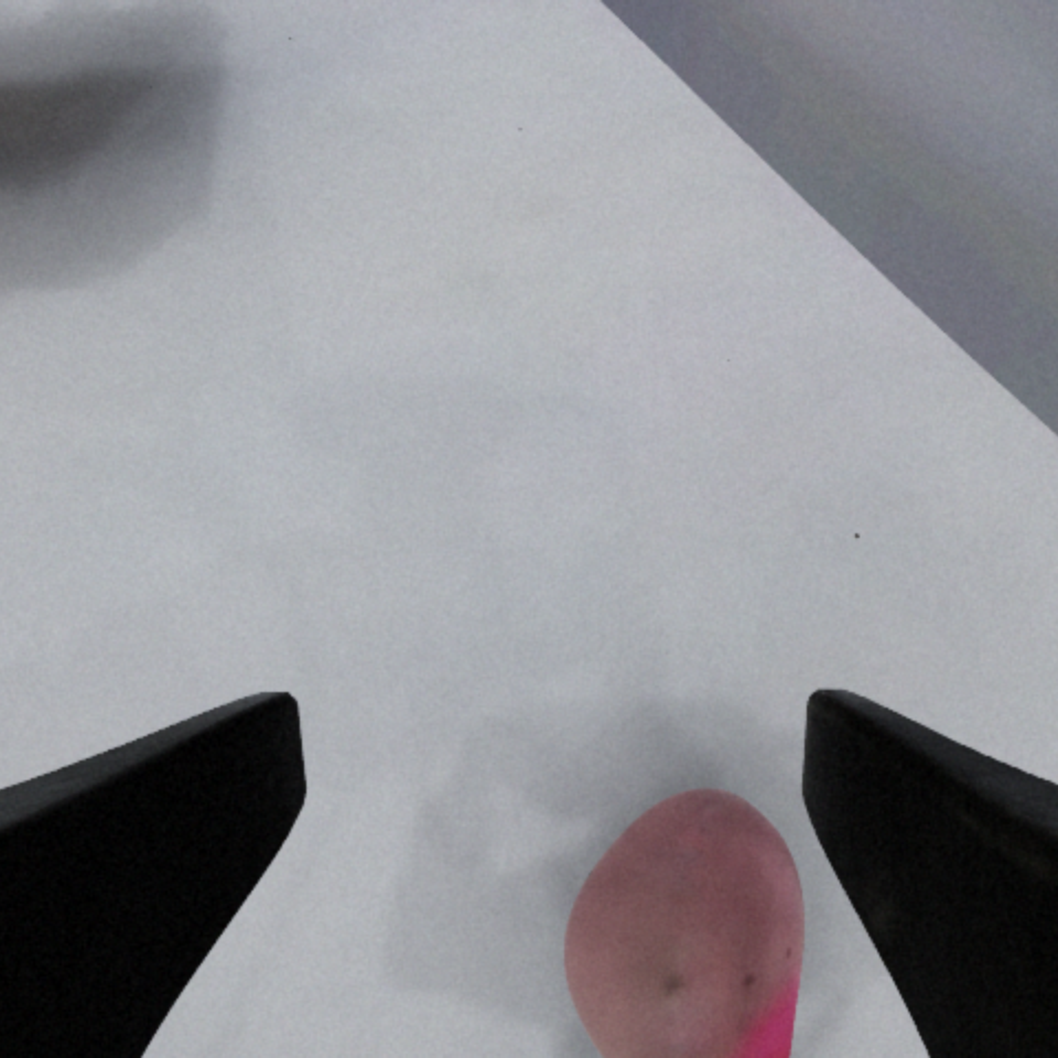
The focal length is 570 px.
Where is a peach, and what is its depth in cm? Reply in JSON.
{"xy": [715, 953], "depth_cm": 12.0}
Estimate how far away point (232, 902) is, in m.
0.08
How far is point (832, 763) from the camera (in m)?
0.09
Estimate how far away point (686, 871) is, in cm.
12.9
